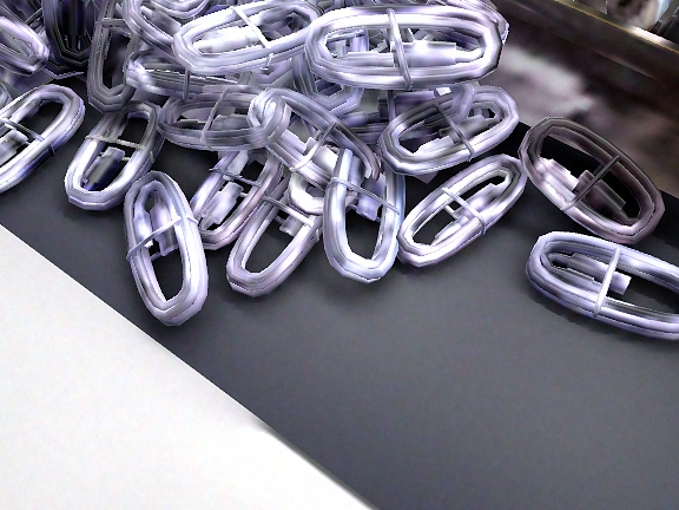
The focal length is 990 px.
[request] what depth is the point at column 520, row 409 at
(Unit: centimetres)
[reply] 38 cm
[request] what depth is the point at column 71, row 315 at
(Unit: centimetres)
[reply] 41 cm
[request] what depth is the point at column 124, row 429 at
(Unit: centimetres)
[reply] 38 cm
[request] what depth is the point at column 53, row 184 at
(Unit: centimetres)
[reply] 45 cm
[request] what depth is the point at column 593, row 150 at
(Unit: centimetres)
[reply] 41 cm
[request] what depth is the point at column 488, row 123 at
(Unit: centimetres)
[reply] 43 cm
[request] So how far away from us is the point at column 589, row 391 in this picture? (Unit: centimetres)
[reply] 38 cm
